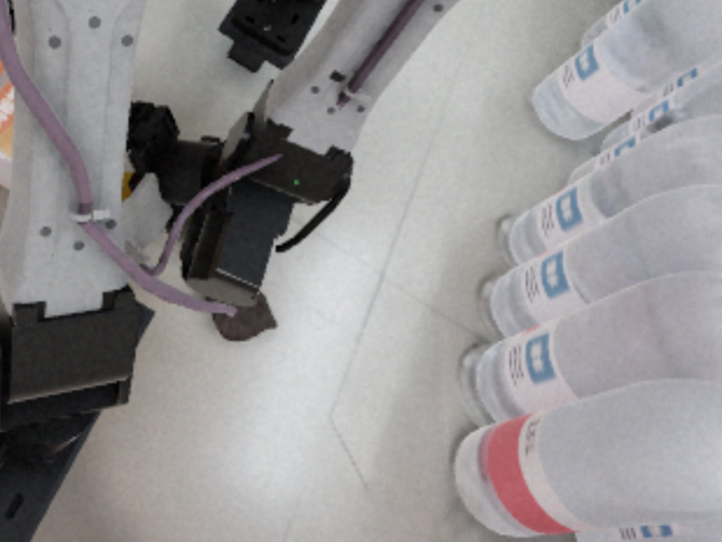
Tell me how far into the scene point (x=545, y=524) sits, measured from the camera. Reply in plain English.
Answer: Point (x=545, y=524) appears at a camera distance of 71.6 centimetres.
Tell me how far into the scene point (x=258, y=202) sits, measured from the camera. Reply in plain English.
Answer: Point (x=258, y=202) appears at a camera distance of 56.1 centimetres.
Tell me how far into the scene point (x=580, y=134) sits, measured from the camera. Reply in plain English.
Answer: Point (x=580, y=134) appears at a camera distance of 104.6 centimetres.
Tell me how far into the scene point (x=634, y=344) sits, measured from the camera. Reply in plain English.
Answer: Point (x=634, y=344) appears at a camera distance of 67.4 centimetres.
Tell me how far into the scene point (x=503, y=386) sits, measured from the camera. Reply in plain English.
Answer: Point (x=503, y=386) appears at a camera distance of 79.8 centimetres.
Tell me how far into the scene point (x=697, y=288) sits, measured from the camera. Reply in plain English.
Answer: Point (x=697, y=288) appears at a camera distance of 65.0 centimetres.
